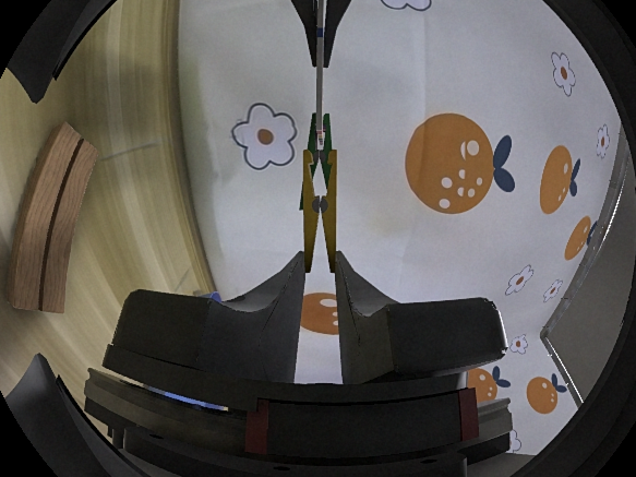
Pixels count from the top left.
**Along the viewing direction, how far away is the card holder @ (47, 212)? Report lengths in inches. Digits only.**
4.0

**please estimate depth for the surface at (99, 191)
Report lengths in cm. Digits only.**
17.8

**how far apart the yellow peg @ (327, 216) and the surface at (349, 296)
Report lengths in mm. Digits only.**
66

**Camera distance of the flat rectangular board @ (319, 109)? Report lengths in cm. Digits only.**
10.6

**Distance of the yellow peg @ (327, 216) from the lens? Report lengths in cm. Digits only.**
13.8

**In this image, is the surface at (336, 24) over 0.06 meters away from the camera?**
Yes

